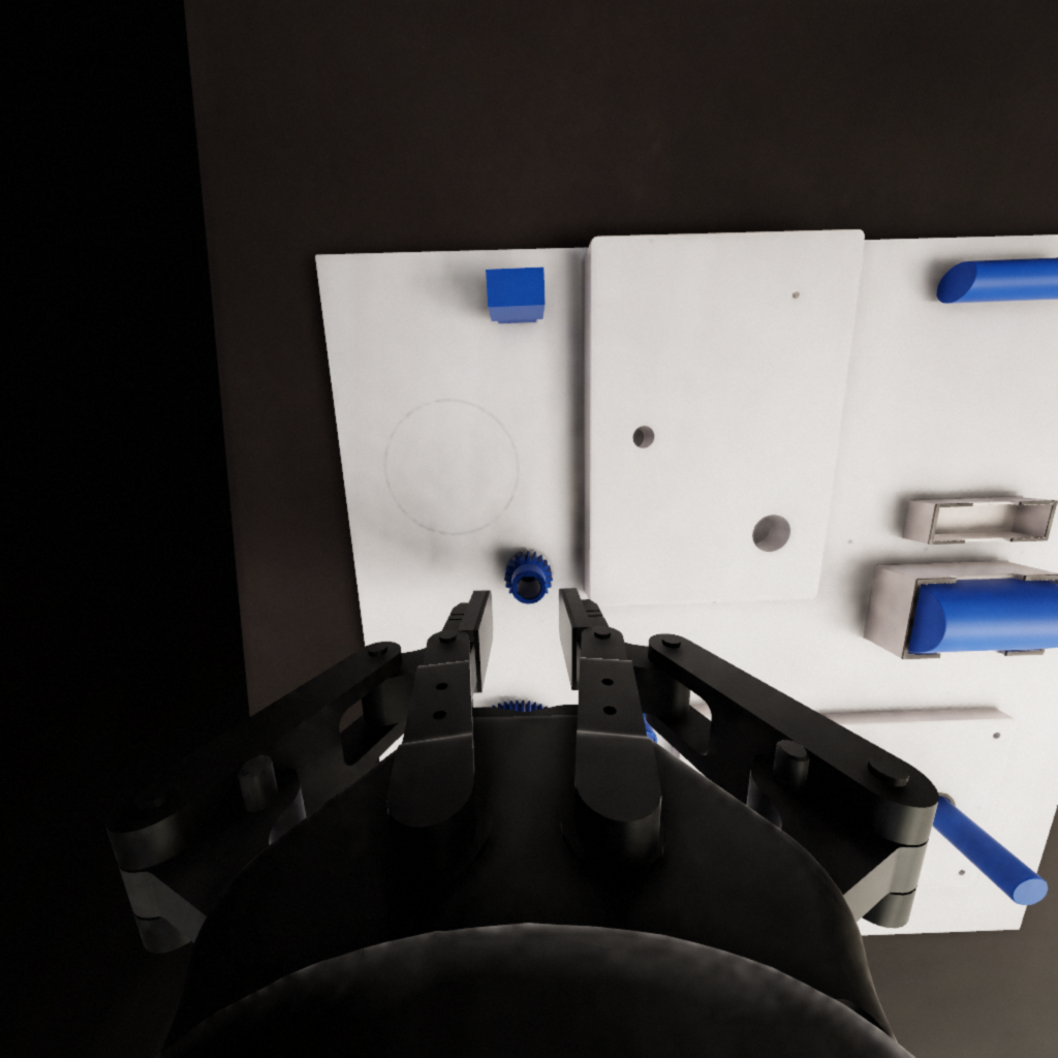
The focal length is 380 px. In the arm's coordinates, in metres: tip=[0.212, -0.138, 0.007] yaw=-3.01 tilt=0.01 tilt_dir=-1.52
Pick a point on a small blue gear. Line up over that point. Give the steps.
Small blue gear: pixel (543, 569)
Going straight down, the gripper lands at: (525, 601)
Gap right in the image ~ 0.010 m
Gap up in the image ~ 0.011 m
Image right, in the arm's axes = (cos(yaw), sin(yaw)) = (cos(-3.01), sin(-3.01)) = (-0.991, -0.131)
Image up, in the arm's axes = (-sin(yaw), cos(yaw)) = (0.131, -0.991)
Move = gap right * image right + gap up * image up = 0.010 * (-0.991, -0.131) + 0.011 * (0.131, -0.991) = (-0.008, -0.012) m
Goal = tip + move = (0.212, -0.138) + (-0.008, -0.012) = (0.204, -0.150) m
Distance to move = sqrt((-0.008)**2 + (-0.012)**2) = 0.014 m
Lined up to begin with (within 0.02 m)? 0.014 < 0.02, so yes
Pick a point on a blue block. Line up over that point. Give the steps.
Blue block: pixel (507, 288)
Going straight down, the gripper lands at: (525, 601)
Gap right in the image ~ -0.003 m
Gap up in the image ~ 0.122 m
Image right, in the arm's axes = (cos(yaw), sin(yaw)) = (cos(-3.01), sin(-3.01)) = (-0.991, -0.131)
Image up, in the arm's axes = (-sin(yaw), cos(yaw)) = (0.131, -0.991)
Move = gap right * image right + gap up * image up = -0.003 * (-0.991, -0.131) + 0.122 * (0.131, -0.991) = (0.019, -0.121) m
Goal = tip + move = (0.212, -0.138) + (0.019, -0.121) = (0.231, -0.259) m
Distance to move = sqrt(0.019**2 + (-0.121)**2) = 0.122 m
Lined up to begin with (within 0.02 m)? 0.122 >= 0.02, so no
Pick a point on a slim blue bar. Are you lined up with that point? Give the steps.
Slim blue bar: pixel (1007, 286)
Going straight down, the gripper lands at: (525, 601)
Gap right in the image ~ 0.195 m
Gap up in the image ~ 0.123 m
Image right, in the arm's axes = (cos(yaw), sin(yaw)) = (cos(-3.01), sin(-3.01)) = (-0.991, -0.131)
Image up, in the arm's axes = (-sin(yaw), cos(yaw)) = (0.131, -0.991)
Move = gap right * image right + gap up * image up = 0.195 * (-0.991, -0.131) + 0.123 * (0.131, -0.991) = (-0.177, -0.147) m
Goal = tip + move = (0.212, -0.138) + (-0.177, -0.147) = (0.035, -0.285) m
Distance to move = sqrt((-0.177)**2 + (-0.147)**2) = 0.230 m
Lined up (within 0.02 m)? 0.230 >= 0.02, so no
